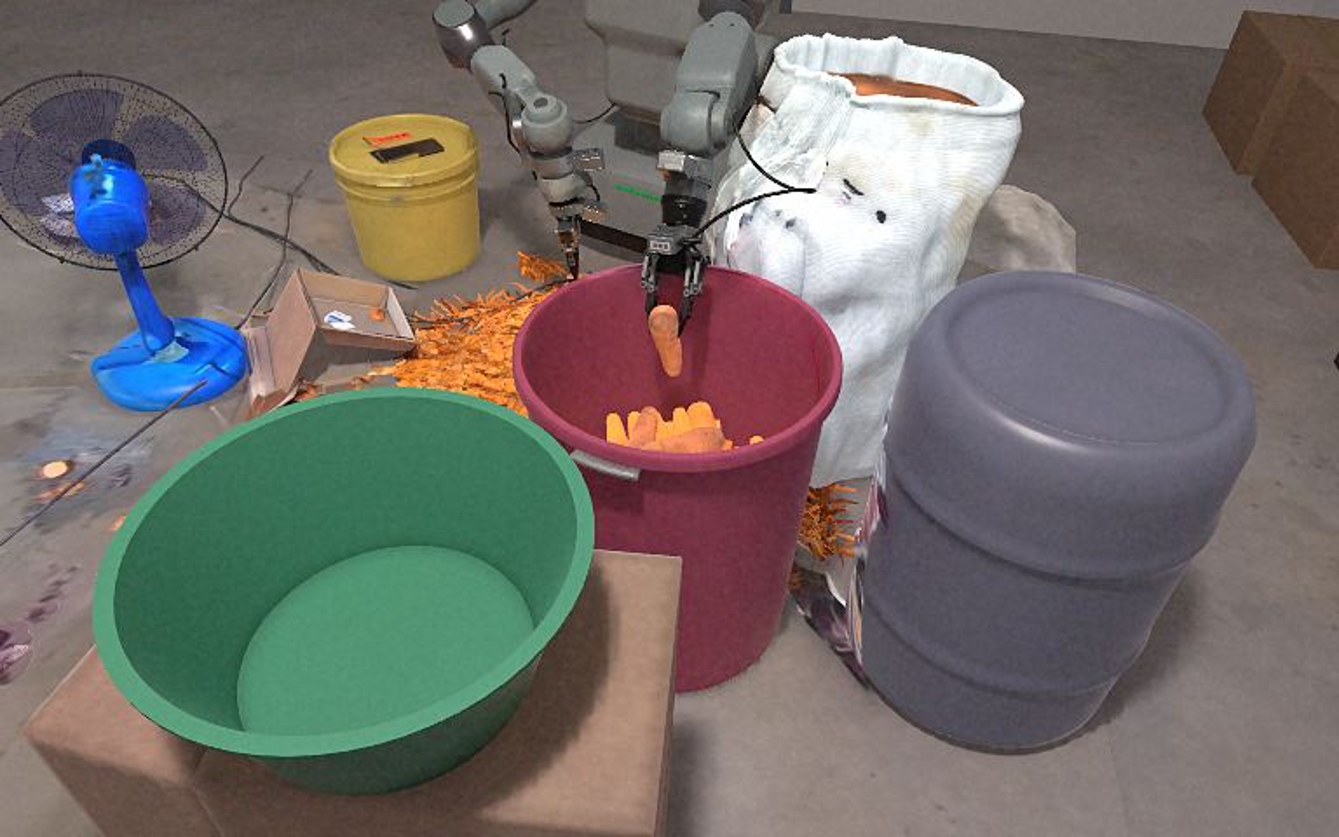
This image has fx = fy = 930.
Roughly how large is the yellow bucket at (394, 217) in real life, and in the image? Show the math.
Actual size ≈ 43.7 cm
Edges: (403, 113), (405, 280)
Size in the image = √((405 - 403)² + (280 - 113)²) = 167 px
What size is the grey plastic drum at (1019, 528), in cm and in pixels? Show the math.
Actual size ≈ 68.5 cm
Edges: (929, 727), (1130, 286)
Size in the image = √((1130 - 929)² + (727 - 286)²) = 485 px
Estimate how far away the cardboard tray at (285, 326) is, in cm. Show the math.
Actual size ≈ 35.2 cm
Edges: (247, 355), (392, 291)
Size in the image = √((392 - 247)² + (355 - 291)²) = 158 px
Depth = focal length × actual size / size in the image = 930 × 35.2 / 158 = 207.2 cm
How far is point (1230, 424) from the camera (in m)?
1.049
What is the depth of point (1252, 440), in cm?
107.6
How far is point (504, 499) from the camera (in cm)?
93.3
